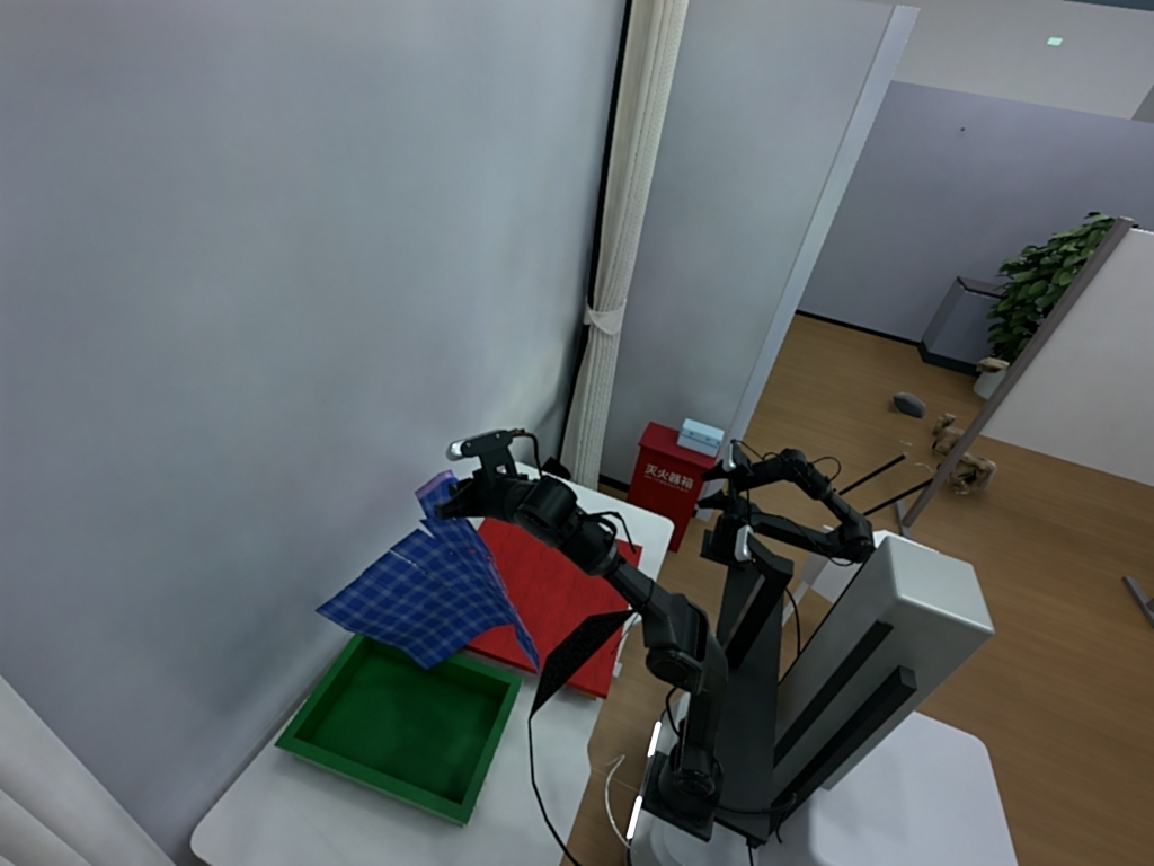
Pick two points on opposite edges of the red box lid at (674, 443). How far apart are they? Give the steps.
Physical size: about 34.3 cm
Opposite edges: (643, 432), (716, 458)
Size in pixels = sqrt((716 - 643)^2 + (458 - 432)^2) = 77 px
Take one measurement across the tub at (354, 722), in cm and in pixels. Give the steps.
Physical size: about 38.0 cm
Opposite edges: (318, 683), (494, 753)
Size in pixels = sqrt((494 - 318)^2 + (753 - 683)^2) = 189 px
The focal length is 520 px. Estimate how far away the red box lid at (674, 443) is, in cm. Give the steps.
Distance = focal length * physical size / size in pixels = 520 * 34.3 / 77 = 231.6 cm
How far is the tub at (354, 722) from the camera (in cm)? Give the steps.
Distance = focal length * physical size / size in pixels = 520 * 38.0 / 189 = 104.6 cm
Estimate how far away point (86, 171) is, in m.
0.48
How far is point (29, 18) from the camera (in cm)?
41.1
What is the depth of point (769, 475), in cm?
117.8
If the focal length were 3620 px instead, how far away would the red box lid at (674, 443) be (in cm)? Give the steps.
Distance = focal length * physical size / size in pixels = 3620 * 34.3 / 77 = 1612.5 cm
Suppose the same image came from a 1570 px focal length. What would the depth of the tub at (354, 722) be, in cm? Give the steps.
Distance = focal length * physical size / size in pixels = 1570 * 38.0 / 189 = 315.7 cm
